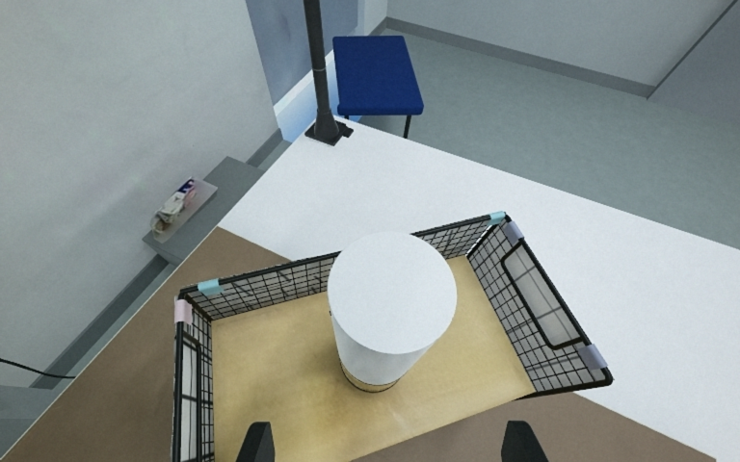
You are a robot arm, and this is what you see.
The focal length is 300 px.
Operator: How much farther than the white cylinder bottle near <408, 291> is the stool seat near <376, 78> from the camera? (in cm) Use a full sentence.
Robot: The offset in depth of the stool seat near <376, 78> relative to the white cylinder bottle near <408, 291> is 123.9 cm.
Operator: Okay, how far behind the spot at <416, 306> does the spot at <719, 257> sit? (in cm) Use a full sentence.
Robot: The front-to-back separation from the spot at <416, 306> back to the spot at <719, 257> is 41.7 cm.
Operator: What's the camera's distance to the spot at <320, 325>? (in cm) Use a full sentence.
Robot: The camera depth at the spot at <320, 325> is 29.7 cm.
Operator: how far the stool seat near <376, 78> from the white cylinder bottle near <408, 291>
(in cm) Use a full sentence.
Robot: The straight-line distance between the stool seat near <376, 78> and the white cylinder bottle near <408, 291> is 143.3 cm.
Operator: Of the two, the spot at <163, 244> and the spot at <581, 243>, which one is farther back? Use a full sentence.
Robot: Comparing the spot at <581, 243> and the spot at <163, 244>, the more distant object is the spot at <163, 244>.
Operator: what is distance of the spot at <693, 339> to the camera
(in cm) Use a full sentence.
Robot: The distance between the lens and the spot at <693, 339> is 46.4 cm.
